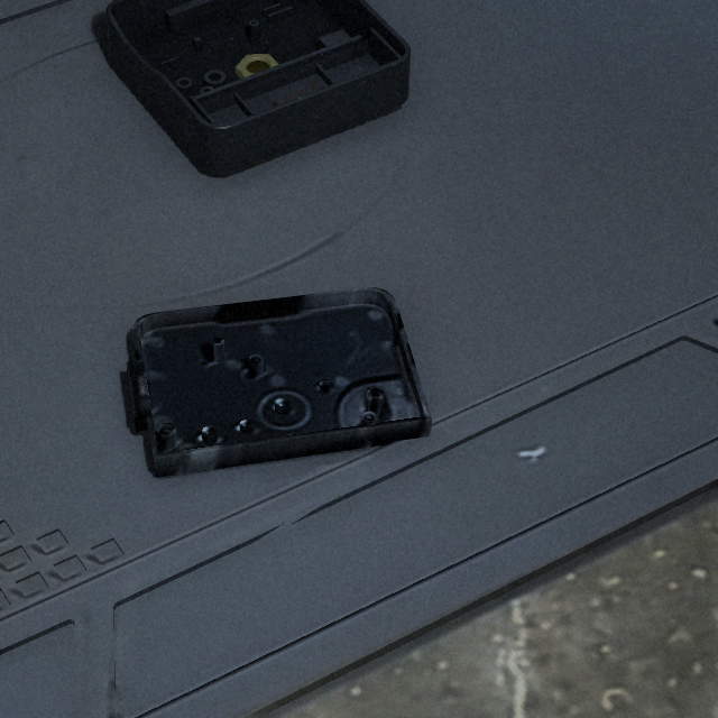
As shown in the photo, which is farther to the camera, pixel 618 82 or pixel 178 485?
pixel 618 82

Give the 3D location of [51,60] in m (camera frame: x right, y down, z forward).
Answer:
(-0.076, -0.074, 0.524)

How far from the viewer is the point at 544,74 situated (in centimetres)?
52.2

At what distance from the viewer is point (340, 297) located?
460 millimetres

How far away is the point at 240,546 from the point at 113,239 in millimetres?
94

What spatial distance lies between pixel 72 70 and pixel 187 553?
15.6 cm

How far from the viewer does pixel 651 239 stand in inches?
18.95

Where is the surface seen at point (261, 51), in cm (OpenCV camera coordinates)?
(-2.4, -7.5, 51.9)

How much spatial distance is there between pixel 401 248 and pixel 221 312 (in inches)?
1.85

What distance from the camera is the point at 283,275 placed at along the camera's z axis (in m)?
0.47

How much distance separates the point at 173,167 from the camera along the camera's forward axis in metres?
0.50

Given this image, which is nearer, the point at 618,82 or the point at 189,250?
the point at 189,250

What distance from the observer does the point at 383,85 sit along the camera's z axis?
0.50 m

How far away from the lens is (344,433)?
431 mm

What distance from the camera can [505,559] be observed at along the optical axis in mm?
415

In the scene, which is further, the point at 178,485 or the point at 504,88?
the point at 504,88

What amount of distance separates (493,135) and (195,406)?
0.368ft
